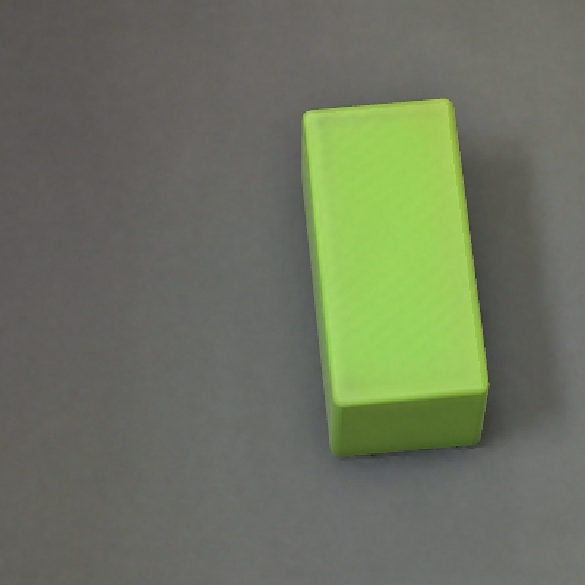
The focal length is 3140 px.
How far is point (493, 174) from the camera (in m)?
0.646
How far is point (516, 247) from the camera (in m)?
0.640
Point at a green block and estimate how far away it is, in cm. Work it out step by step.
Pixel: (386, 321)
Edge pixels: (376, 105), (413, 450)
Apparent span = √((413 − 376)² + (450 − 105)²) = 347 px
True span ≈ 6.8 cm
Depth = focal length × true span / apparent span = 3140 × 6.8 / 347 = 61.5 cm
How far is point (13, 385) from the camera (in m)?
0.626
